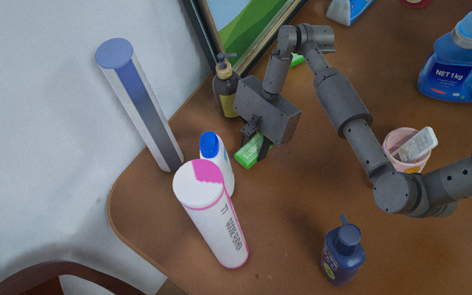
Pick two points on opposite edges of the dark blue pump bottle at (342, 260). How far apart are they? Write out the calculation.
Physical size ~ 8.7 cm
Opposite edges: (323, 244), (357, 273)
Size in pixels = sqrt((357 - 323)**2 + (273 - 244)**2) = 45 px
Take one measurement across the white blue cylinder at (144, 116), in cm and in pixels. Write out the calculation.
Physical size ~ 6.3 cm
Opposite edges: (133, 122), (160, 108)
Size in pixels = sqrt((160 - 133)**2 + (122 - 108)**2) = 30 px
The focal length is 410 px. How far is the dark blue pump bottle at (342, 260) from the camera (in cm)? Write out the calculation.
Depth = focal length * physical size / size in pixels = 410 * 8.7 / 45 = 79.3 cm
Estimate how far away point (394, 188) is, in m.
0.569
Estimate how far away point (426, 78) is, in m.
1.009
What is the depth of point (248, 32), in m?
1.127
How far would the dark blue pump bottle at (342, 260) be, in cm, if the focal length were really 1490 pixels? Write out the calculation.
Depth = focal length * physical size / size in pixels = 1490 * 8.7 / 45 = 288.1 cm
